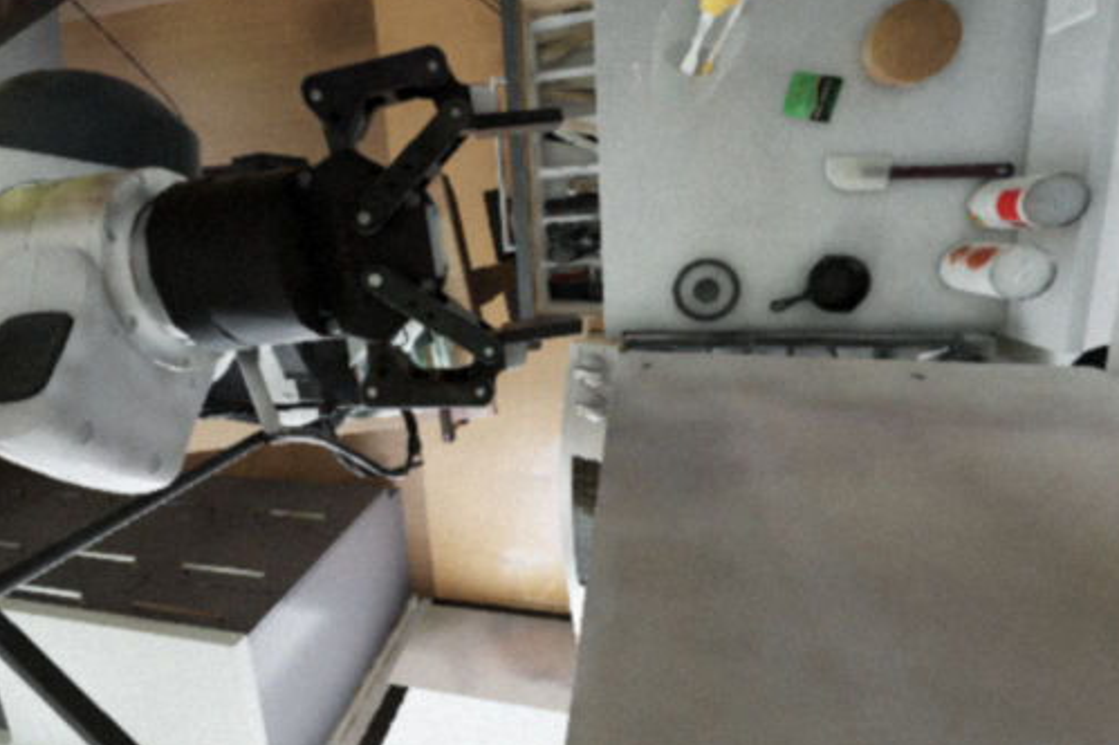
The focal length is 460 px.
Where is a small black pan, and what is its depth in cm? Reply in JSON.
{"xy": [853, 283], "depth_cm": 75.9}
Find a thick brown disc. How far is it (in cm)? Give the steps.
Pixel: (898, 34)
Opposite edges: (883, 13), (941, 71)
Apparent size = √((941 − 883)² + (71 − 13)²) = 82 px
Actual size ≈ 11.7 cm
Depth = focal length × actual size / apparent size = 460 × 11.7 / 82 = 65.6 cm
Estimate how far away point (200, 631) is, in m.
1.257
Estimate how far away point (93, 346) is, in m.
0.151
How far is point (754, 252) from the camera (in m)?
0.785
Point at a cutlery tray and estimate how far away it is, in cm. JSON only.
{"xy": [581, 59], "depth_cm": 93.2}
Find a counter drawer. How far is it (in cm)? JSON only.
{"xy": [528, 288], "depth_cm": 92.6}
